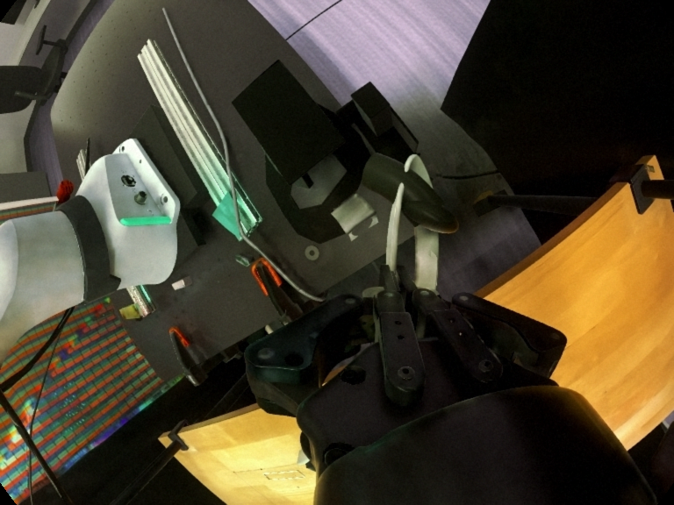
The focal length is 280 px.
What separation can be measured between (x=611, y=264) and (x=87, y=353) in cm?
135.3

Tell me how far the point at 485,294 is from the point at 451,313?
236 mm

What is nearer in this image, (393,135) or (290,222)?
(393,135)

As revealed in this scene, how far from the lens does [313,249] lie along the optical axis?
345mm

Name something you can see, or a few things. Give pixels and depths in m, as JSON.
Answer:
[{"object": "white curved band", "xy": [406, 192], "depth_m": 0.163}]

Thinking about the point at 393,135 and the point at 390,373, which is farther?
the point at 393,135

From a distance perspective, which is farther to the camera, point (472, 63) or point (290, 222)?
point (472, 63)

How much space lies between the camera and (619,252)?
23.6 cm

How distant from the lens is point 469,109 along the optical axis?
79.4cm

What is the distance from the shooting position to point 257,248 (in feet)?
1.070

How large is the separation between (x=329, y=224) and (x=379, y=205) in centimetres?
6.3

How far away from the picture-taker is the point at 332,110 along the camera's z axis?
308 mm

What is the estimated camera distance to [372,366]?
87mm

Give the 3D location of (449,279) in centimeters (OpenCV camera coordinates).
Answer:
(48.2, 11.4, 113.3)

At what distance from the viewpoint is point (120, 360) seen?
2.546 ft

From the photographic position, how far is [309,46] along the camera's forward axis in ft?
3.477

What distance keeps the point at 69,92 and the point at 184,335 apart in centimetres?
74.1

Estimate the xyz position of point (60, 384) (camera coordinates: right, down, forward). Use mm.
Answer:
(-894, 428, 520)
